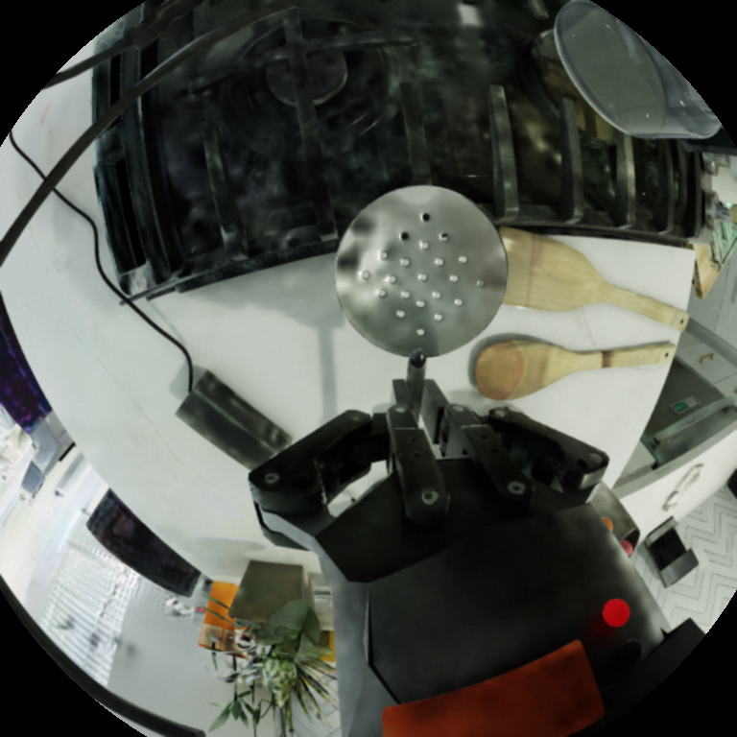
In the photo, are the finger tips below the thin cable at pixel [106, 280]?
Yep.
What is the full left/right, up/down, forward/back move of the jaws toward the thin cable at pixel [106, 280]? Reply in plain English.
About 9.1 inches to the left, 3.3 inches up and 1.0 inches forward.
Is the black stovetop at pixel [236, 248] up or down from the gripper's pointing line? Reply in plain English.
To aim directly at the black stovetop at pixel [236, 248], the end effector must shift, in its own frame, up.
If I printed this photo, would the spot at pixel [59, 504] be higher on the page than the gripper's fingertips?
Nope.
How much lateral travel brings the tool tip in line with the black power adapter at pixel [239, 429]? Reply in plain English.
Roughly 5.4 inches to the left for the black power adapter at pixel [239, 429].
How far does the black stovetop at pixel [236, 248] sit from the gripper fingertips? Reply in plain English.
My estimate: 5.7 inches.
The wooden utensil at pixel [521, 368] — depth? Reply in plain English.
I'd estimate 9.5 inches.
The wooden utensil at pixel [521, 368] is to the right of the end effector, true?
Yep
